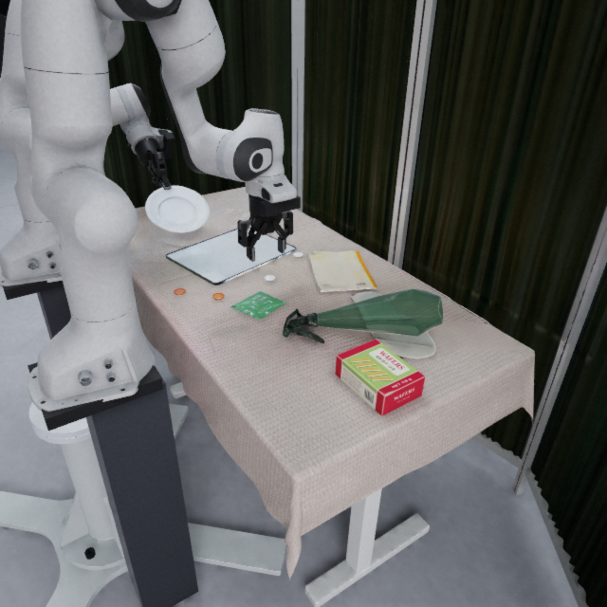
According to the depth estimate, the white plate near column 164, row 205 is 5.0 feet from the camera.
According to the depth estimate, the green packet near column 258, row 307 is 4.0 feet from the camera.
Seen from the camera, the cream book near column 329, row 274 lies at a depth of 4.4 feet.
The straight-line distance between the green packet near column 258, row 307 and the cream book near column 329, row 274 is 0.8 feet.
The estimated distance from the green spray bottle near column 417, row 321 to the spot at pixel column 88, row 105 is 2.3 feet.
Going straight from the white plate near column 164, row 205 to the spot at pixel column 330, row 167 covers 2.1 feet.
